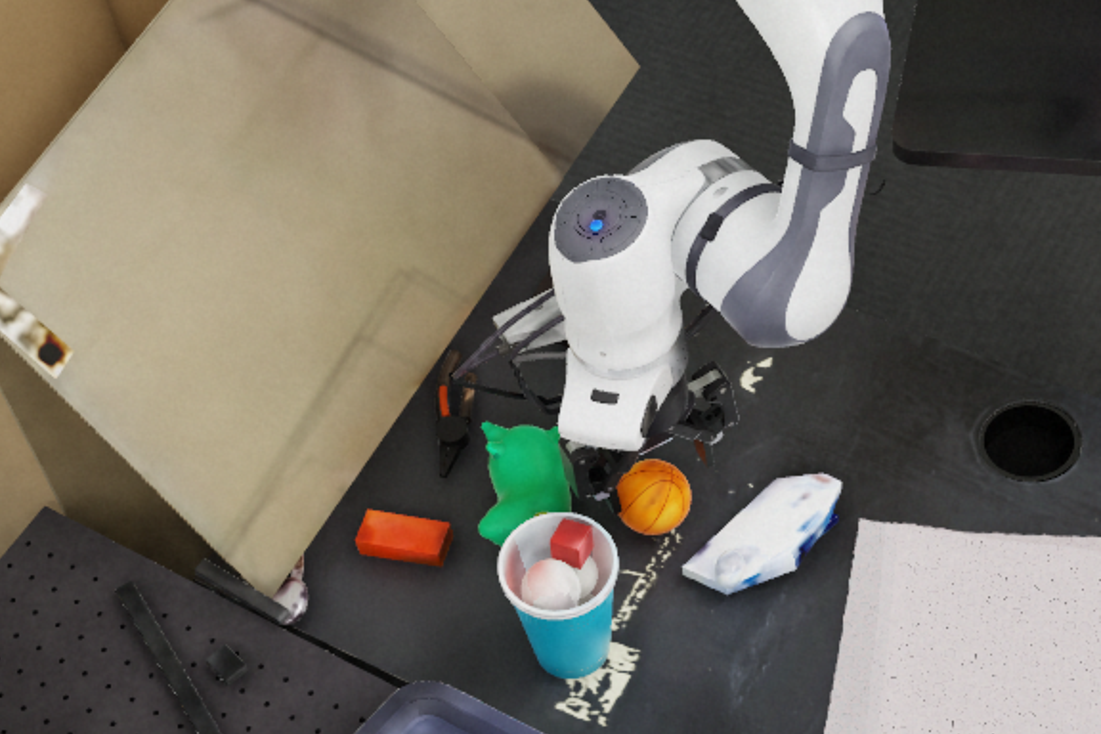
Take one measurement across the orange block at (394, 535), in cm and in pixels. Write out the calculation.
True span ≈ 7.7 cm
Opposite edges: (359, 530), (449, 545)
Apparent span = √((449 − 359)² + (545 − 530)²) = 91 px
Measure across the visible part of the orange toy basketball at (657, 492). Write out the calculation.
True span ≈ 6.2 cm
Opposite edges: (626, 523), (680, 470)
Apparent span = √((680 − 626)² + (523 − 470)²) = 76 px
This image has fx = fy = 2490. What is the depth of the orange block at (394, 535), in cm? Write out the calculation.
Distance = focal length × true span / apparent span = 2490 × 7.7 / 91 = 210.7 cm
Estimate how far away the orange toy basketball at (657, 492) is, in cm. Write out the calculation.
Distance = focal length × true span / apparent span = 2490 × 6.2 / 76 = 203.1 cm
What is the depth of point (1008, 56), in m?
2.067
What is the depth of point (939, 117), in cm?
204.3
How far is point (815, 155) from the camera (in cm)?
170.5
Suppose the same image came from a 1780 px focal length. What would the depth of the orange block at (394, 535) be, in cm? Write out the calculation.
Distance = focal length × true span / apparent span = 1780 × 7.7 / 91 = 150.6 cm
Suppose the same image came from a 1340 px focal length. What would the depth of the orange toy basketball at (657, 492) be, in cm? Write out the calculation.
Distance = focal length × true span / apparent span = 1340 × 6.2 / 76 = 109.3 cm
